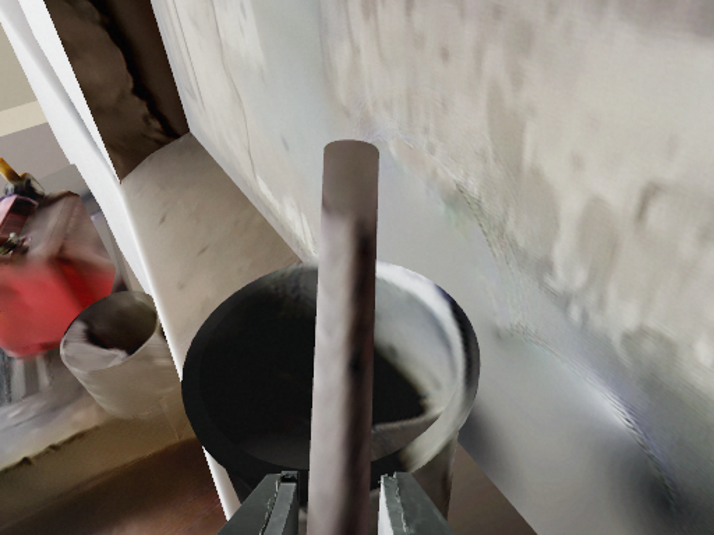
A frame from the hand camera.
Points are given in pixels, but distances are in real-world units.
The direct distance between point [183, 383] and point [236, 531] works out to 15.6 centimetres.
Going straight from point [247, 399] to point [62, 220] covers 89.0 centimetres.
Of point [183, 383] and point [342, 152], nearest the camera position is point [342, 152].
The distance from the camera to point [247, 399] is 27.9 centimetres.
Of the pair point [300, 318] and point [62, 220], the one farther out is point [62, 220].
